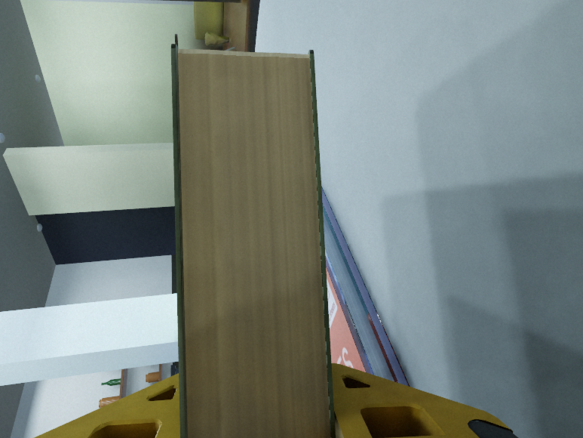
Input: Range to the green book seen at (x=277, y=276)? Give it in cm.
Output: 6.5 cm
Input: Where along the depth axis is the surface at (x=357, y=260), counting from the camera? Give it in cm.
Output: 31.4 cm
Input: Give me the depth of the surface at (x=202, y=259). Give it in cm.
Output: 6.2 cm
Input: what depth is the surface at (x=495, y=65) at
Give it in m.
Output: 0.164 m
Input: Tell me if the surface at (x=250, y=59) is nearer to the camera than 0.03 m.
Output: nope
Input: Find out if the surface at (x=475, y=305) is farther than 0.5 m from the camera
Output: nope
